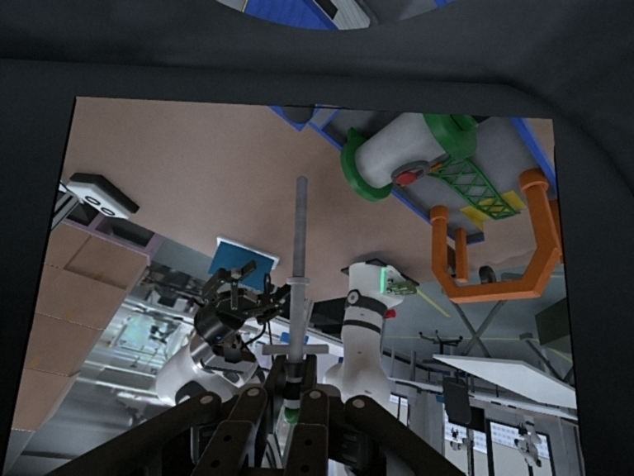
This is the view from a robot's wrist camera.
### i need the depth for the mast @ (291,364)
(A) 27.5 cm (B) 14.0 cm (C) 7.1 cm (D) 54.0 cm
B

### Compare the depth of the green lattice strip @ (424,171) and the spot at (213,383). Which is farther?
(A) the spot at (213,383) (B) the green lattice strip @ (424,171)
A

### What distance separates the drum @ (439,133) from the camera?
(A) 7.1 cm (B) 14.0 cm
B

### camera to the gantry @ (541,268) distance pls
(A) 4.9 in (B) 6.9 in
B

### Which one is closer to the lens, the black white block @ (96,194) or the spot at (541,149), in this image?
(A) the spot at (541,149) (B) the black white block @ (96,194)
A

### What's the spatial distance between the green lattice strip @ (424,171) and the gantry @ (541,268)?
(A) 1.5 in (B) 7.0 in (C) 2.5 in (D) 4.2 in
D

